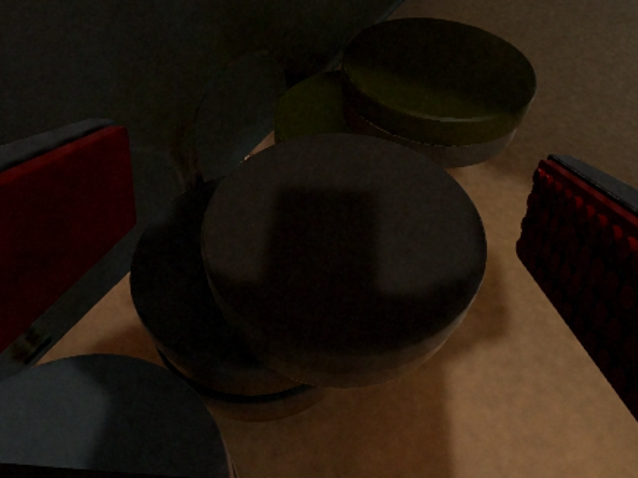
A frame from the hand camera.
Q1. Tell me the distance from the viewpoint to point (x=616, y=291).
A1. 62 millimeters

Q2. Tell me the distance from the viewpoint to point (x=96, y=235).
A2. 84 millimeters

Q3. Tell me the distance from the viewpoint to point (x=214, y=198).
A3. 132 millimeters

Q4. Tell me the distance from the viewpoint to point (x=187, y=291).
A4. 142 millimeters

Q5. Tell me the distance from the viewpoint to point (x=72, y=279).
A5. 78 millimeters

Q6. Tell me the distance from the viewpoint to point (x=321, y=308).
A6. 110 millimeters

